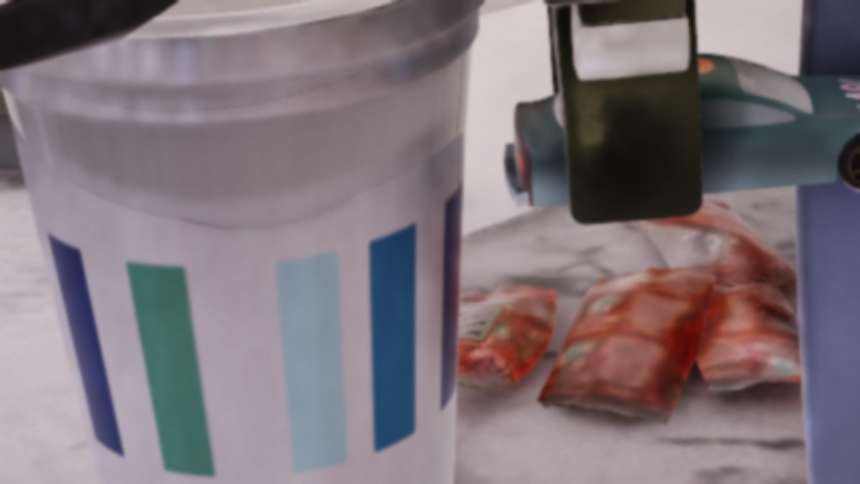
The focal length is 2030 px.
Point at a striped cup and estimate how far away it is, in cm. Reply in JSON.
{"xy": [351, 323], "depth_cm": 34.7}
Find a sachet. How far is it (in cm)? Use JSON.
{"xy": [637, 318], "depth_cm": 47.0}
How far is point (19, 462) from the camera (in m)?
0.44
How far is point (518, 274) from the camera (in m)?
0.52
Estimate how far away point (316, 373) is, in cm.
34.8
